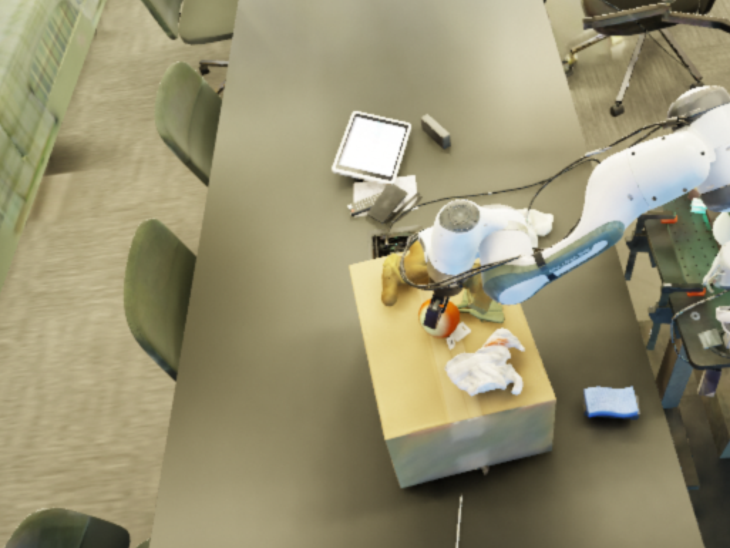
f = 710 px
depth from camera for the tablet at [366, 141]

2.25 m

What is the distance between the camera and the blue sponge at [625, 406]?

1.60 m

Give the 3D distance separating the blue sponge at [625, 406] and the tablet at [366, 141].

1.14 m

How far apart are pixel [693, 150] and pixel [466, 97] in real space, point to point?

1.38 m

